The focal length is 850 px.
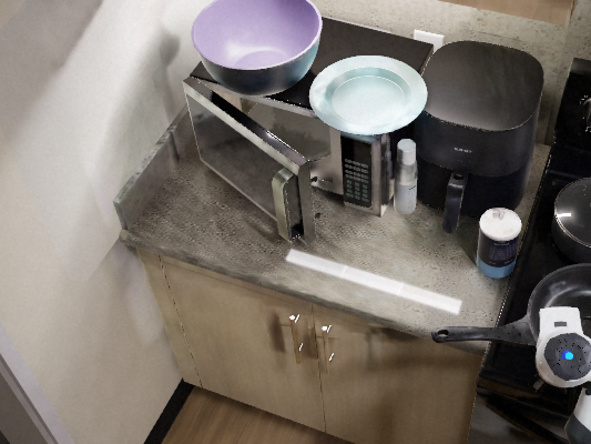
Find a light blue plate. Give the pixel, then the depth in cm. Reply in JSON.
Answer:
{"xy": [349, 104], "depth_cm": 181.4}

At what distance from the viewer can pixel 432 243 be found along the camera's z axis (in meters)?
1.917

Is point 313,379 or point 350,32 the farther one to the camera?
point 313,379

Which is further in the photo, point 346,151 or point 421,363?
point 421,363

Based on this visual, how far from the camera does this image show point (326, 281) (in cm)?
187.3

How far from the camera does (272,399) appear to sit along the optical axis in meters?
2.434

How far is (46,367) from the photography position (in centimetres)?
188.5

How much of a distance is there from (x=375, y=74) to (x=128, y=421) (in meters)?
1.182

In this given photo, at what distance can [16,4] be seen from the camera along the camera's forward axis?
4.785 ft

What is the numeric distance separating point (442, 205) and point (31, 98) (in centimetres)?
91.6

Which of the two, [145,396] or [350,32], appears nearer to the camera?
[350,32]

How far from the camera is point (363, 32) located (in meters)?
1.971

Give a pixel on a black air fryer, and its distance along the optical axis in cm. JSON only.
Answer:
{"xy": [467, 110], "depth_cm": 176.5}

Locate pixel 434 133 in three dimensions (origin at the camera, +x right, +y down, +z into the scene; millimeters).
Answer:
(293, -186, 1797)

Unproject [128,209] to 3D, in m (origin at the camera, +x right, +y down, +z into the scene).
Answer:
(-0.386, -0.029, 1.979)

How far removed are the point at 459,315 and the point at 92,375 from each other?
0.910 meters

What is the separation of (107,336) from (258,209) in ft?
1.621

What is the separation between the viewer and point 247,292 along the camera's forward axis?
2.031 meters

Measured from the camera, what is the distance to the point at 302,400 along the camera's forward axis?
2358 millimetres

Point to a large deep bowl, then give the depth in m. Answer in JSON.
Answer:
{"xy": [234, 34], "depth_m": 1.943}
